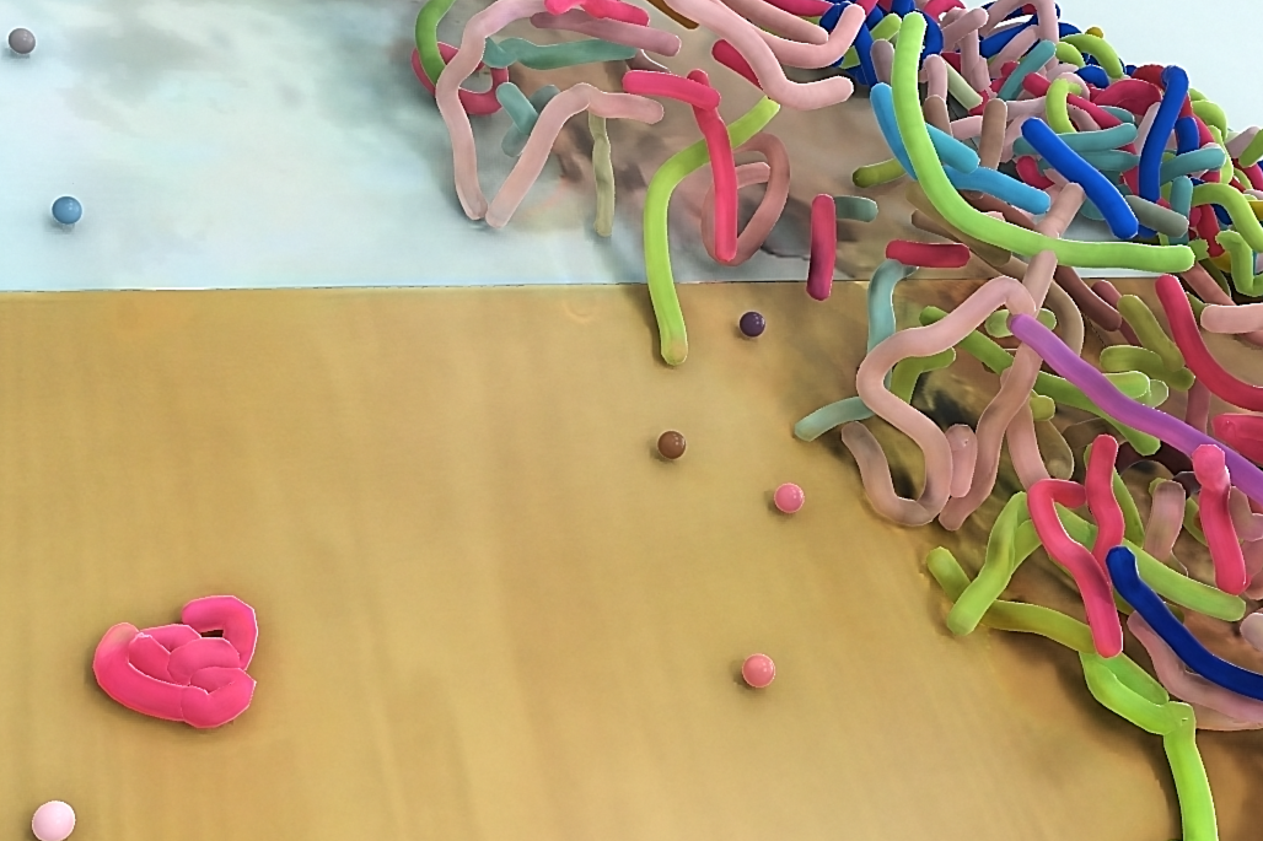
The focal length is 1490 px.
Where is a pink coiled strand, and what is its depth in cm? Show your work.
Location: (152, 656)
Opposite edges: (93, 661), (250, 661)
Apparent size = 250 - 93 = 157 px
Actual size ≈ 3.0 cm
Distance = focal length * actual size / apparent size = 1490 * 3.0 / 157 = 28.5 cm
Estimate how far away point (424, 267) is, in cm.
39.6
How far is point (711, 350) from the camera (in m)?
0.402
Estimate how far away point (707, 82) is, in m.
0.419
